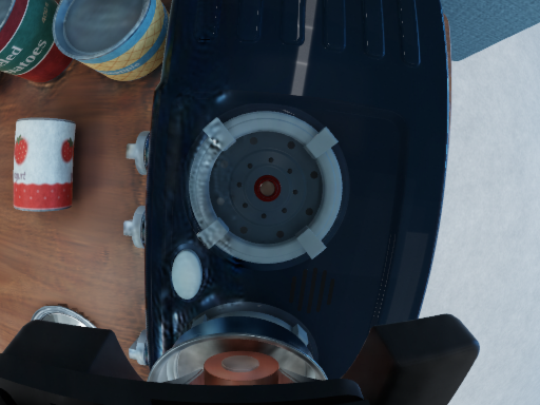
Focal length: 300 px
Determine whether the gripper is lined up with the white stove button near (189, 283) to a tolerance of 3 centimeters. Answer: No
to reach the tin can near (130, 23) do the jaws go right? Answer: No
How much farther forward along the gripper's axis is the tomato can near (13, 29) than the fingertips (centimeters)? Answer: I'd say 4.8 centimeters.
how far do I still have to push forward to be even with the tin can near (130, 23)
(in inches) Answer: Still 2.5 inches.
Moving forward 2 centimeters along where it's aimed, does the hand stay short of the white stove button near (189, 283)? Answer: Yes
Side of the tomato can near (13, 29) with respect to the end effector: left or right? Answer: That's left.
